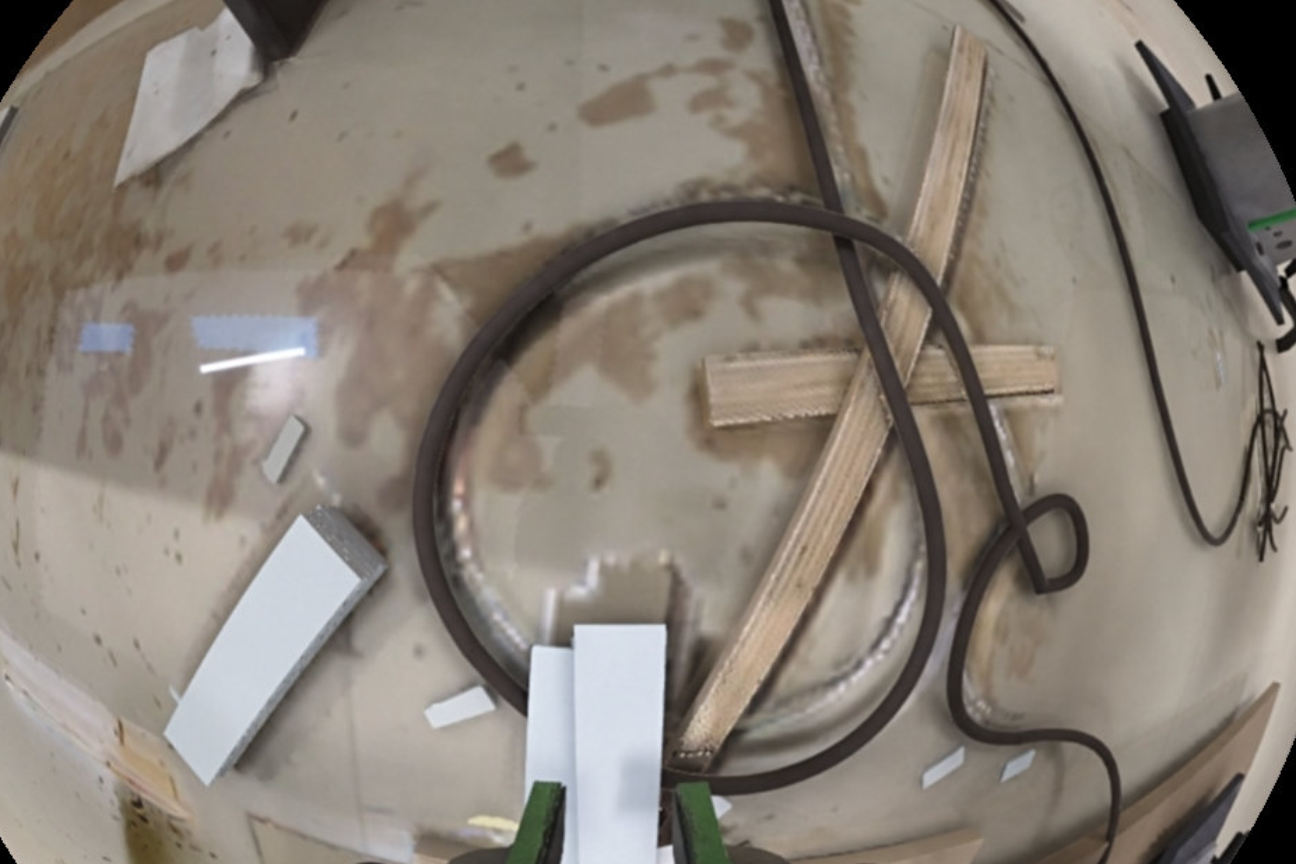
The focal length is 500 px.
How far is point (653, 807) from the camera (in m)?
0.132
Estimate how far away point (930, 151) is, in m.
0.148
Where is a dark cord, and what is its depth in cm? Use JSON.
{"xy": [422, 471], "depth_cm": 14.0}
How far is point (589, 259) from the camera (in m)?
0.137
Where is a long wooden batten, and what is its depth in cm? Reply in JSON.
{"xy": [716, 699], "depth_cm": 14.7}
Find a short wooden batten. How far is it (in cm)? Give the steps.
Position in the image: (790, 375)
Edges: (783, 350), (788, 417)
Size in the image = sqrt((788 - 783)^2 + (417 - 350)^2) = 67 px
Physical size ≈ 2.1 cm
Depth = focal length * physical size / size in the image = 500 * 2.1 / 67 = 15.7 cm
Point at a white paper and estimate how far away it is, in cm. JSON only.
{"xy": [193, 108], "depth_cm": 12.8}
